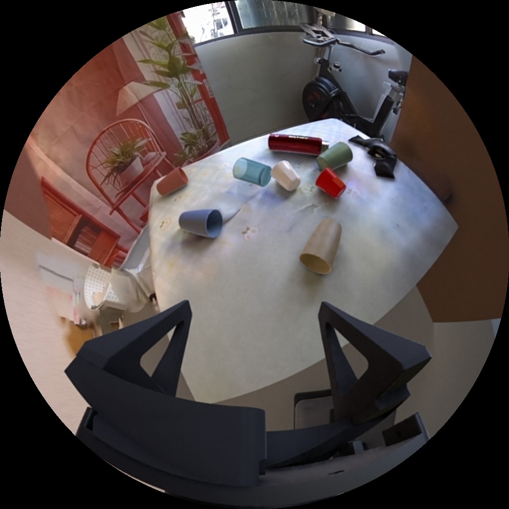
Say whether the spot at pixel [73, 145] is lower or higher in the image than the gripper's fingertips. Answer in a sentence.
The spot at pixel [73, 145] is higher in the image.
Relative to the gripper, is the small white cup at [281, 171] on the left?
no
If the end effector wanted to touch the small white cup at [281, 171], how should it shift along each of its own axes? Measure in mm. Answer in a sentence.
The fingertips will meet the small white cup at [281, 171] after a gripper-frame move of 64mm to the right, 104mm up and 386mm forward.
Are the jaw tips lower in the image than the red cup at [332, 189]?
Yes.
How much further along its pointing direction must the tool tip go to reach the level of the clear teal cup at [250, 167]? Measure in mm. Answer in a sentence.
To be level with the clear teal cup at [250, 167], the gripper must still advance 405mm.
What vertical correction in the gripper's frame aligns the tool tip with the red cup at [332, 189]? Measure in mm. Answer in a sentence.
The TCP, moving up or down in the gripper's own frame to center on the red cup at [332, 189], needs to go 68mm up.
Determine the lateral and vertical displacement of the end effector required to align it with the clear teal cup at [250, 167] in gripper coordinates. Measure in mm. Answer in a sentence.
The alignment correction needed for the clear teal cup at [250, 167] in the gripper's own frame is 17mm to the left and 115mm up.
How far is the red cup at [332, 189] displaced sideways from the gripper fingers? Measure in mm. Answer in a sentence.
Measured sideways from the fingers, the position of the red cup at [332, 189] is 190mm to the right.
